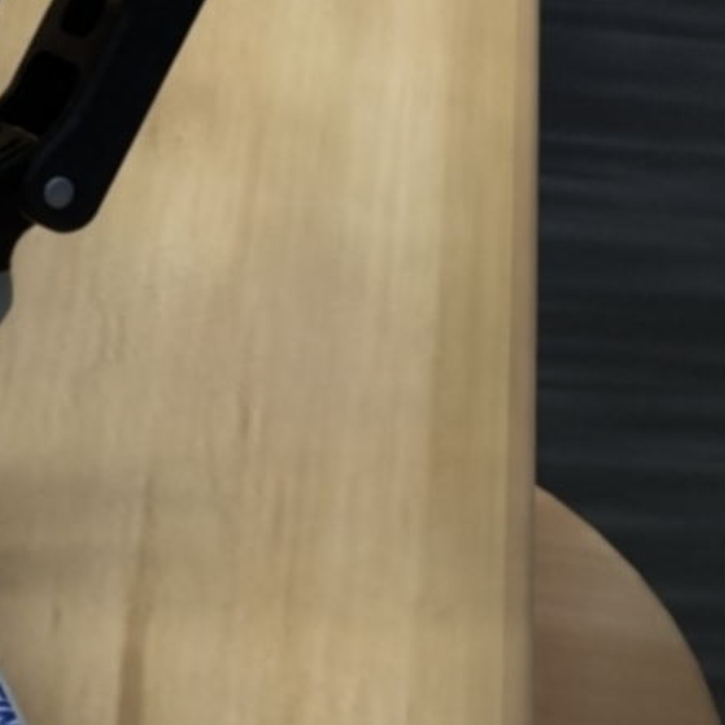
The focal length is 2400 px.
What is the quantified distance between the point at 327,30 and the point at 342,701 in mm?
183

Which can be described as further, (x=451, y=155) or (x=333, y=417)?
(x=451, y=155)

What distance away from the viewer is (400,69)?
0.523 metres

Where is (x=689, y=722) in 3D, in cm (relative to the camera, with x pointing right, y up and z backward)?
(12.0, -13.2, -88.4)

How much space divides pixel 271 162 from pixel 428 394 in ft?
0.223

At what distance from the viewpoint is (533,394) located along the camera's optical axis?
464 mm

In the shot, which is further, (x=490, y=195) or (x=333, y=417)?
(x=490, y=195)

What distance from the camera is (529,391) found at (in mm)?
463

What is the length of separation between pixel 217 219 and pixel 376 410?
56 millimetres

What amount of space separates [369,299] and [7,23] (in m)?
0.104

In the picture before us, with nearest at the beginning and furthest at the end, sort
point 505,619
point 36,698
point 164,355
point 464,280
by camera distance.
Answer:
point 36,698 < point 505,619 < point 164,355 < point 464,280

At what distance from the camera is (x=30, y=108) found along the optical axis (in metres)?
0.387

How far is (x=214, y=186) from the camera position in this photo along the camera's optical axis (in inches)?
18.99

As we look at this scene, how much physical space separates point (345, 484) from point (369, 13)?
0.471ft

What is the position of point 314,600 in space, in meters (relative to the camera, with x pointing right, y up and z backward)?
(-0.008, -0.041, -0.412)

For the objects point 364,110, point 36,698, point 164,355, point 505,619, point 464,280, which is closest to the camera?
point 36,698

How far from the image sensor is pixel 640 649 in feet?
2.966

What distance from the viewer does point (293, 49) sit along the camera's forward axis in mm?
520

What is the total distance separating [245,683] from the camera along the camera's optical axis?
1.300ft

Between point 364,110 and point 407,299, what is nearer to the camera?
point 407,299

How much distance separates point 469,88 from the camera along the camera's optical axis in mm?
524

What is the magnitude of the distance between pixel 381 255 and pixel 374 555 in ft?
0.260

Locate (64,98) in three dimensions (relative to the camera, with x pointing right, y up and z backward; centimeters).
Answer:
(-4.8, 4.3, -38.8)
